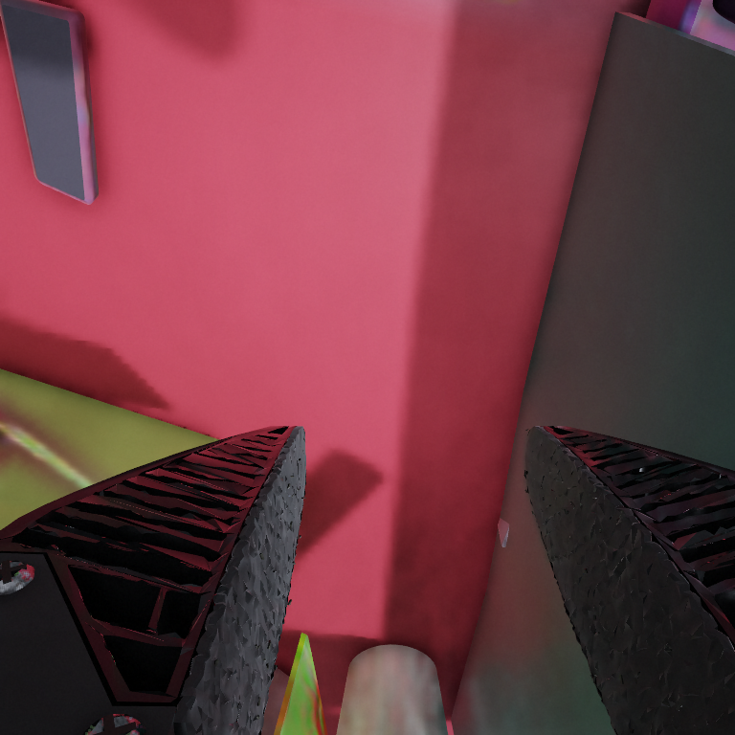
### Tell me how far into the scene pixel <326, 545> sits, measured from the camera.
38 centimeters.

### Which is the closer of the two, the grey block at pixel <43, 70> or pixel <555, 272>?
The grey block at pixel <43, 70>.

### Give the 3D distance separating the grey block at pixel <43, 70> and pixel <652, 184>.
20 centimeters.

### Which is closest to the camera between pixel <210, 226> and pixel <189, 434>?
Pixel <210, 226>.

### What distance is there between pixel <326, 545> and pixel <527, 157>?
22 centimeters.

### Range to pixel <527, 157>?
27 centimeters.

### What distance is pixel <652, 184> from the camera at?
21 centimeters.

